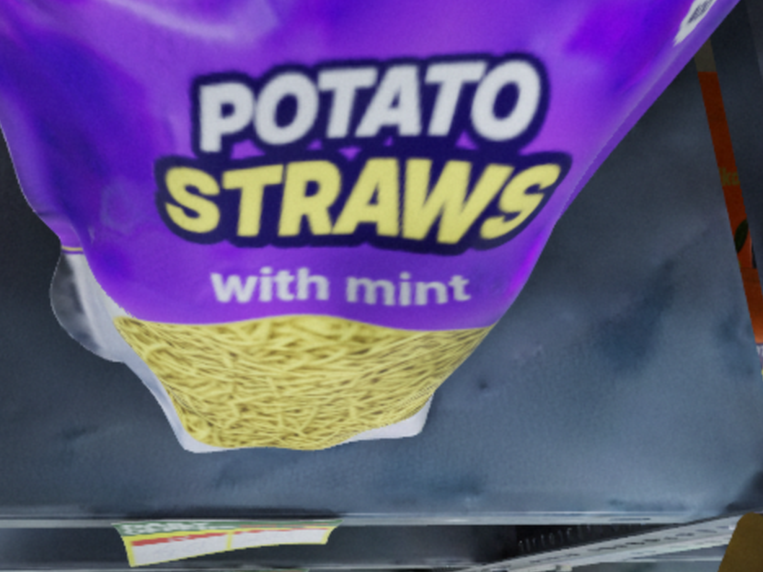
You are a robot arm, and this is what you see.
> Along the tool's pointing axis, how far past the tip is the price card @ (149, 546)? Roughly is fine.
Looks like 19cm.
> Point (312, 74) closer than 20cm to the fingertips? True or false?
true
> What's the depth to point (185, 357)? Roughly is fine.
Close to 26cm.
